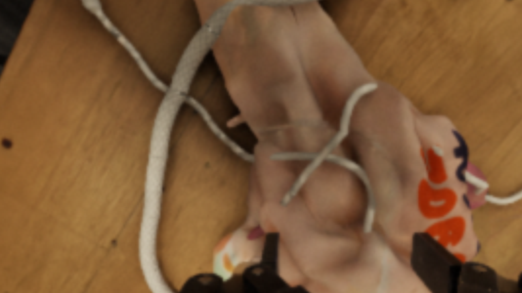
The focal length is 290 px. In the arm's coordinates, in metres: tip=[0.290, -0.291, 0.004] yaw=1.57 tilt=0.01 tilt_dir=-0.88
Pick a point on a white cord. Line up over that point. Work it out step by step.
White cord: pixel (313, 159)
Going straight down, the gripper lands at: (333, 215)
Offset right in the picture ≈ -0.015 m
Offset up in the picture ≈ 0.042 m
Picture right, in the arm's axes = (cos(yaw), sin(yaw)) = (cos(1.57), sin(1.57)) = (0.001, 1.000)
Picture up, in the arm's axes = (-sin(yaw), cos(yaw)) = (-1.000, 0.001)
Move = offset right * picture right + offset up * picture up = -0.015 * (0.001, 1.000) + 0.042 * (-1.000, 0.001) = (-0.042, -0.015) m
Target = tip + move = (0.290, -0.291) + (-0.042, -0.015) = (0.248, -0.306) m
Distance to move = sqrt((-0.042)^2 + (-0.015)^2) = 0.045 m
Lined up to begin with (within 0.02 m)? 0.045 >= 0.02, so no
